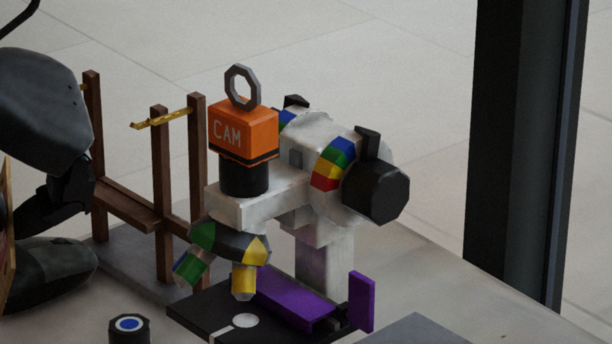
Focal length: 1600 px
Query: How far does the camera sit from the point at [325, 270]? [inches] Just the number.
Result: 43.4
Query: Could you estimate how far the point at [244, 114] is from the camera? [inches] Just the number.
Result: 39.7
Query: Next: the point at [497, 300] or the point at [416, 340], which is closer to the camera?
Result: point at [416, 340]
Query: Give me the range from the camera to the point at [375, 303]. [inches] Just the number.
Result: 50.7
